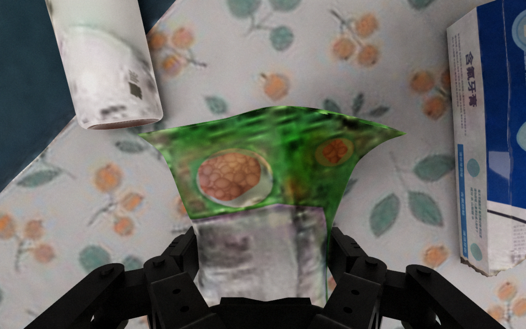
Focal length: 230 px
(1) What about the white bottle seen at (x=99, y=60), within 0.073 meters of the jaw tips? True or false?
Solution: false
